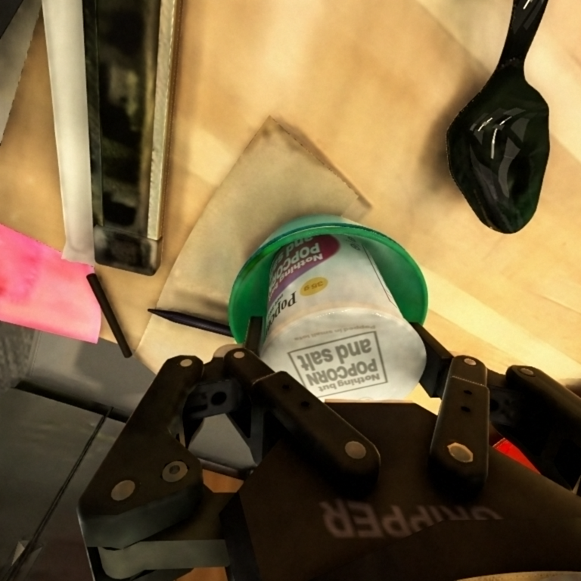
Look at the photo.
| depth to the dark pen at [166, 314] | 0.23 meters |
| point [414, 106] depth from viewpoint | 0.17 meters |
| spatial distance the thin black stick at [98, 293] to the dark pen at [166, 314] | 0.05 meters |
| distance from camera to the spirit level at [127, 70] | 0.15 meters |
| the wrapped straw at [59, 22] distance from viewpoint | 0.13 meters |
| estimated depth of the thin black stick at [98, 293] | 0.22 meters |
